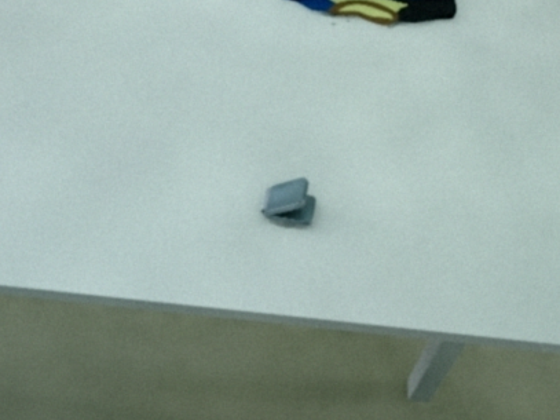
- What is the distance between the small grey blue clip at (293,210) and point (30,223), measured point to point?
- 34.8 cm.
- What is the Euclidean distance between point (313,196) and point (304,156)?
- 8.4 cm.
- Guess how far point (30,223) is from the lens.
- 80.3 cm.
